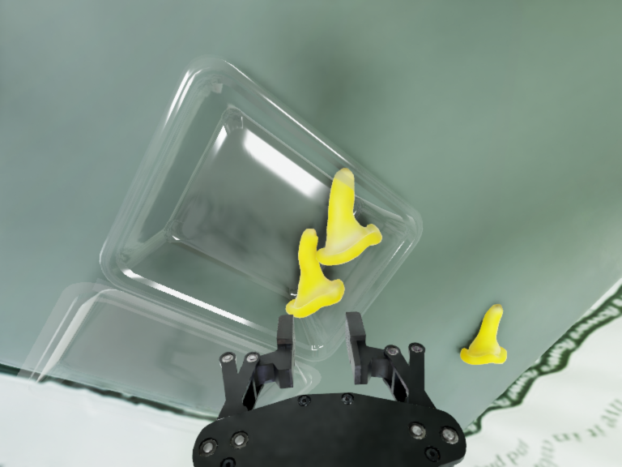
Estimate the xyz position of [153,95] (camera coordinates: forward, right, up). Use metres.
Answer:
(0.177, -0.085, 0.074)

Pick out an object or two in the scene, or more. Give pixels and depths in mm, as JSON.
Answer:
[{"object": "yellow mushroom", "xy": [339, 249], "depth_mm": 221}]

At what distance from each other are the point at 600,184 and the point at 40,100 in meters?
0.405

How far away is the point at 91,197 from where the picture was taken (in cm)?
19.2

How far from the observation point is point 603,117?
255 millimetres

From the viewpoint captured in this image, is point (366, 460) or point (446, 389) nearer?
point (366, 460)

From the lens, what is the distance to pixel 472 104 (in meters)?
0.224

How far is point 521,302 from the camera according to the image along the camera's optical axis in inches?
12.89

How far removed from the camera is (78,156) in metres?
0.181

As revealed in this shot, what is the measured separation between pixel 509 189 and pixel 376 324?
0.156 m

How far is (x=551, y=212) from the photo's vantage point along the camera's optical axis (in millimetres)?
284

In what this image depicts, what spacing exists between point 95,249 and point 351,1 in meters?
0.209

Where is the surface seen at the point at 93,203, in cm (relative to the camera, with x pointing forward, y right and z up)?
(19.3, -12.8, 1.8)

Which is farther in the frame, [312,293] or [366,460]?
[312,293]

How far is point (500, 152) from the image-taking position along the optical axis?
0.806 feet

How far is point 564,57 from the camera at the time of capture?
225 millimetres

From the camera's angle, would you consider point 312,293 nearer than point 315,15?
No

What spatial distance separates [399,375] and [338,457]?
4.4 centimetres
